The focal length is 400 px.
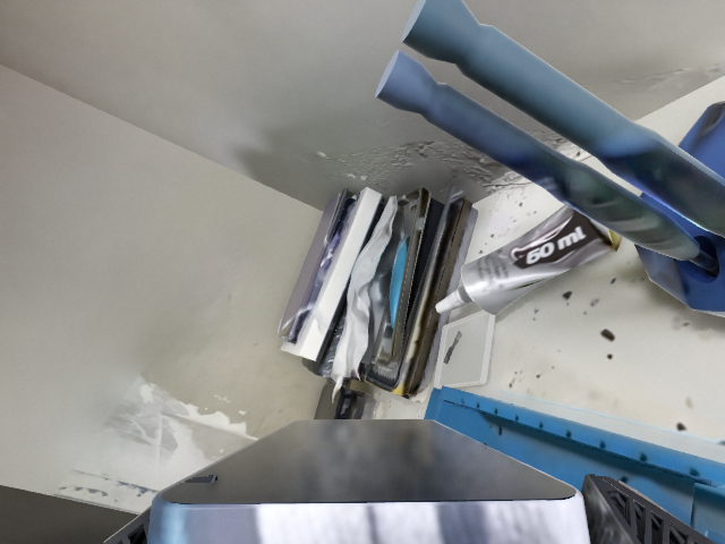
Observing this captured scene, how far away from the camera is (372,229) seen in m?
0.353

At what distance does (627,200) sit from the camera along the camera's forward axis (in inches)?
3.85

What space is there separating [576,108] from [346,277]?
0.272 metres

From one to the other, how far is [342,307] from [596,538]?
0.274m

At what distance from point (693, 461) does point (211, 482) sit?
0.133m

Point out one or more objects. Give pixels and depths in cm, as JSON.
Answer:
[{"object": "silver glue tube", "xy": [506, 275], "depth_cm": 21.6}, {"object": "dark phone case", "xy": [418, 212], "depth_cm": 28.2}, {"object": "small clear box", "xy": [469, 341], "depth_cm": 25.4}, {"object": "crumpled grey sheet", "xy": [355, 346], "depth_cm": 29.1}]

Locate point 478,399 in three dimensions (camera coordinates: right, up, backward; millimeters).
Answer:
(62, -68, -212)

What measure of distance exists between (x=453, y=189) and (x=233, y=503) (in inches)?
10.57

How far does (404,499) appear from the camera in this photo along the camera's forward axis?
0.066 m

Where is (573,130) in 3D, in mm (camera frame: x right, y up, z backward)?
(41, 27, -77)

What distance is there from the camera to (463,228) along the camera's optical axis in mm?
300

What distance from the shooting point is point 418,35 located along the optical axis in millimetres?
67

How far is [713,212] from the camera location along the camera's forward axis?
86 millimetres

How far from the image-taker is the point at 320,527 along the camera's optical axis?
6.3 cm

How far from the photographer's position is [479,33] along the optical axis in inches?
2.67

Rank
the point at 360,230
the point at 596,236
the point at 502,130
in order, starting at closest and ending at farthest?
the point at 502,130
the point at 596,236
the point at 360,230

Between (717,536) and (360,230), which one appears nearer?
(717,536)

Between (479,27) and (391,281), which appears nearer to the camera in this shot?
(479,27)
